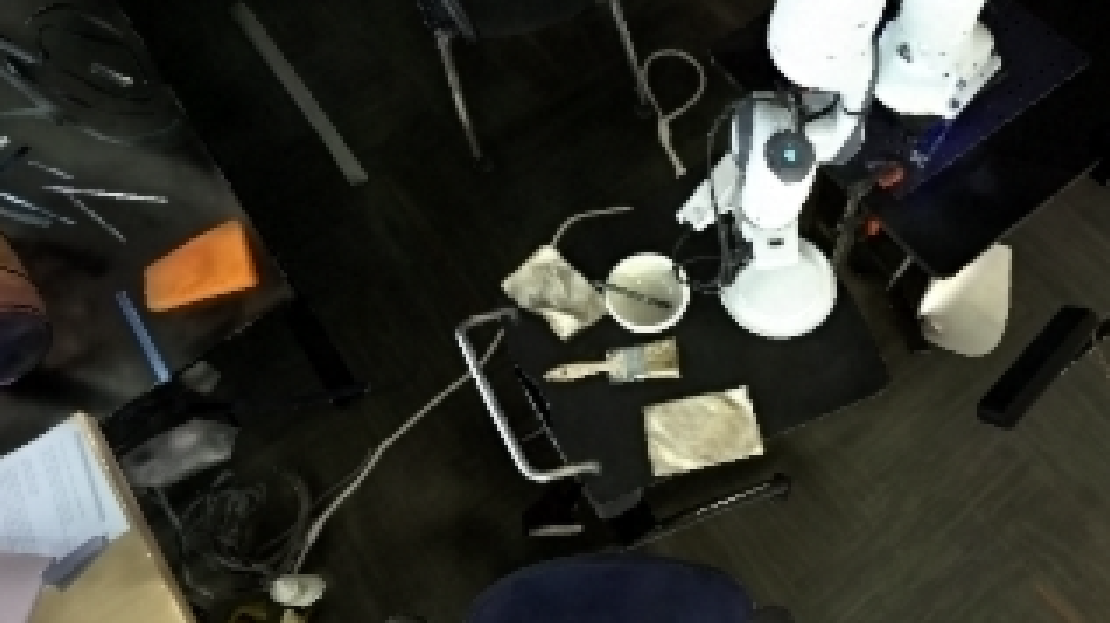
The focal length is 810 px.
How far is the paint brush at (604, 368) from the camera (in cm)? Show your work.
Real size ≈ 20.0 cm
Edges: (550, 377), (675, 357)
Size in the image = √((675 − 550)² + (377 − 357)²) = 127 px
Distance = focal length × real size ÷ size in the image = 810 × 20.0 ÷ 127 = 127.6 cm
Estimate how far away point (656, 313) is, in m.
1.317
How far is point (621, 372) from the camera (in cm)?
126.8
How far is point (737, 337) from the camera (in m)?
1.300
